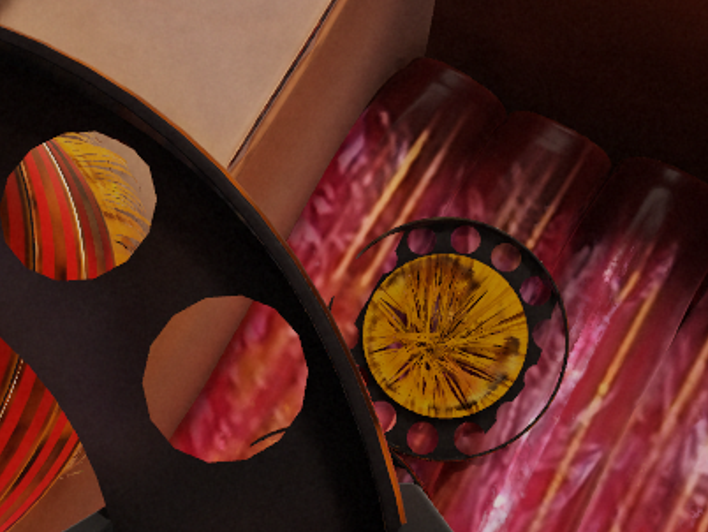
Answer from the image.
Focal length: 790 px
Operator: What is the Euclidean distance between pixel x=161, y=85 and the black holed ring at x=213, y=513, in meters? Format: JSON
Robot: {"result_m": 0.284}
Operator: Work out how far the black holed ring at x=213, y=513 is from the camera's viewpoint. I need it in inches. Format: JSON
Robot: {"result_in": 3.8}
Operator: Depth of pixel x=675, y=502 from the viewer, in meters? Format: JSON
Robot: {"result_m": 0.487}
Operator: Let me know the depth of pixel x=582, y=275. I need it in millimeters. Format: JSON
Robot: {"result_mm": 523}
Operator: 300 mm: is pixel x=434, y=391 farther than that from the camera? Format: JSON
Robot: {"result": true}
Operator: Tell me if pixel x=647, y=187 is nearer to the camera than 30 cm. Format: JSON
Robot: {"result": false}
